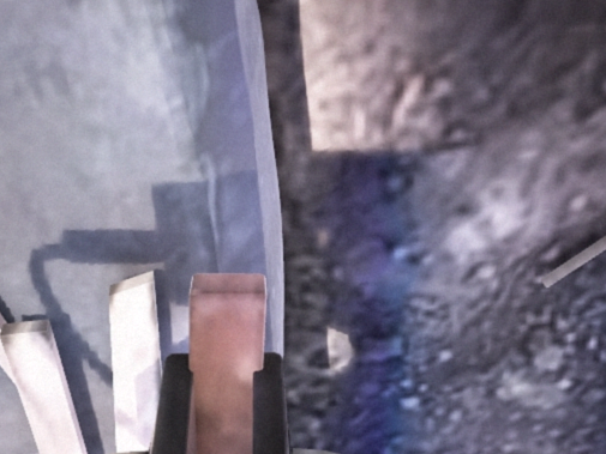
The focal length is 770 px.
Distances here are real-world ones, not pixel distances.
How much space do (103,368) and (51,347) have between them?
23 millimetres

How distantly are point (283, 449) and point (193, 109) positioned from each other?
0.093 meters

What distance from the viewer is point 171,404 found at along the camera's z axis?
141mm

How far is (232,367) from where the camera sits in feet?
0.489

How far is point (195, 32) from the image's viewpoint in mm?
189

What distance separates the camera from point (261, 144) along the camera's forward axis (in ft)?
0.800

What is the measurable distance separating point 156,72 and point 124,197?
34mm

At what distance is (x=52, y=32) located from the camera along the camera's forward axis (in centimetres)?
17.3

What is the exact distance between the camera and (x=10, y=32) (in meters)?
0.173

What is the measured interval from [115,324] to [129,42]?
74 mm

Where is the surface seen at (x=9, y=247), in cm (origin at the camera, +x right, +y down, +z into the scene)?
(-7.8, 0.5, 19.9)

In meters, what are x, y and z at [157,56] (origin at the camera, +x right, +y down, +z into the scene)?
(-0.034, -0.040, 0.178)

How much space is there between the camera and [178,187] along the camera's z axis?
194 millimetres

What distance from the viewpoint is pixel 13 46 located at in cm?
17.4

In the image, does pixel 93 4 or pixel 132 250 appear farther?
pixel 132 250

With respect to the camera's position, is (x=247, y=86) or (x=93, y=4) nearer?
(x=93, y=4)

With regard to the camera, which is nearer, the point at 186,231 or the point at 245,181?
the point at 186,231
